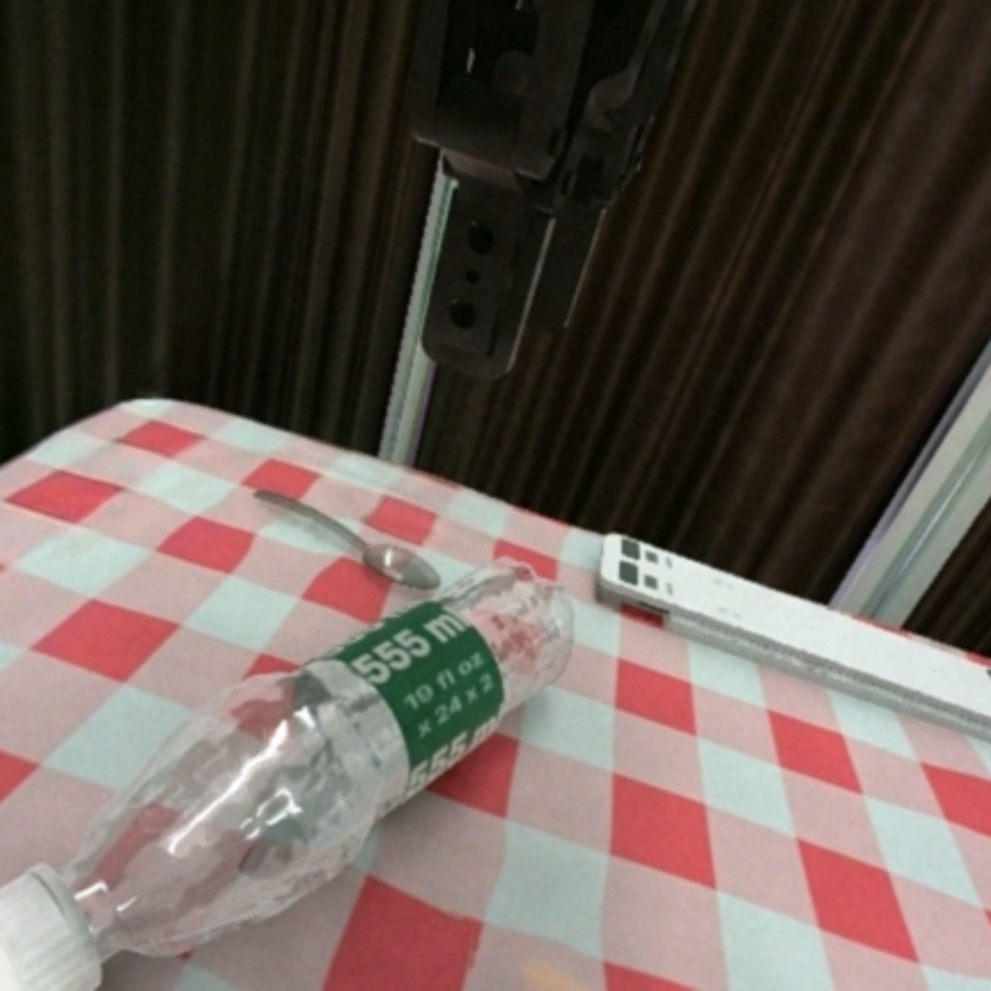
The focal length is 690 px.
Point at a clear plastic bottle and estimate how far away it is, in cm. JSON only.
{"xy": [196, 810], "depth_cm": 17.4}
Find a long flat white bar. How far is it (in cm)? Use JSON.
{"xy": [925, 680], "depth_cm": 39.2}
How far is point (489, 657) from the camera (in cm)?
25.3
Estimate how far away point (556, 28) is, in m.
0.10
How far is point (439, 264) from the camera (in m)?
0.15
